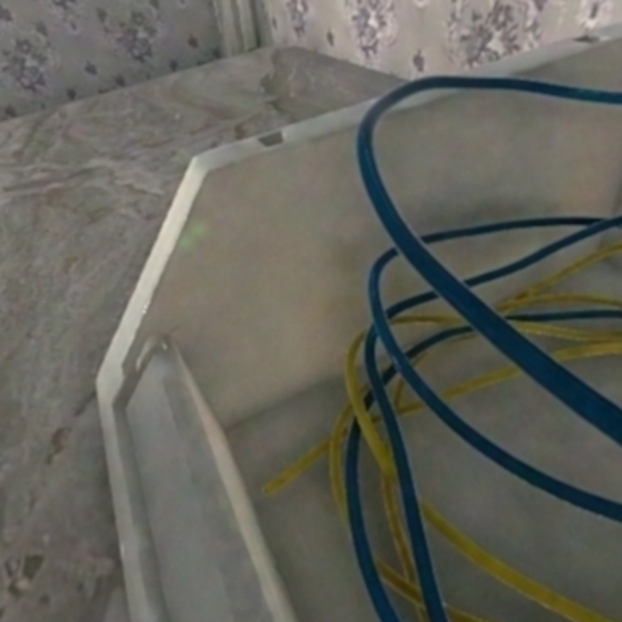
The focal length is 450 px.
Find the distance between point x=202, y=352 and the camera. Reply in plain English.
=> 11.3 cm from the camera.
What's the camera depth reading for point x=471, y=476? Reply in plain English.
=> Approximately 12.2 cm.
Figure out whether point x=165, y=226 or point x=81, y=548 is nearer the camera. Reply in plain English.
=> Point x=165, y=226 is closer to the camera.
How far away does point x=47, y=543 sit from the point where this was shot? Reply in plain English.
=> Close to 11.8 cm.
